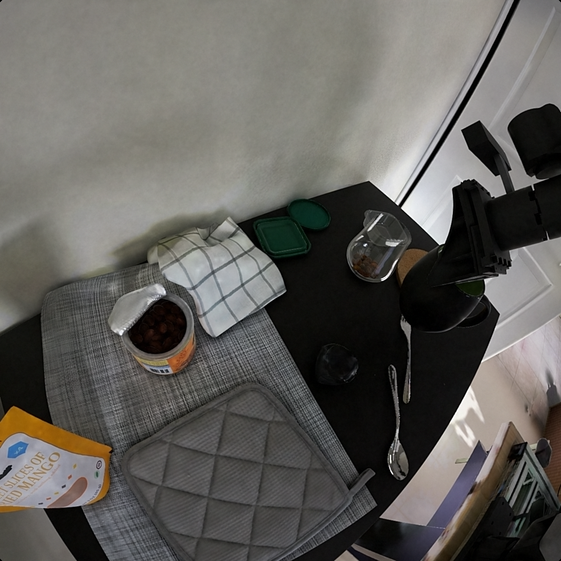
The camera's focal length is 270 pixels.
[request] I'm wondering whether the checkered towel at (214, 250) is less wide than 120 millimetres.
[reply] No.
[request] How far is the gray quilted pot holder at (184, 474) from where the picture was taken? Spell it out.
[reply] Two hundred thirty millimetres.
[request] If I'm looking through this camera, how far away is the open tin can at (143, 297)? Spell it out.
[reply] Two hundred seventy-seven millimetres.
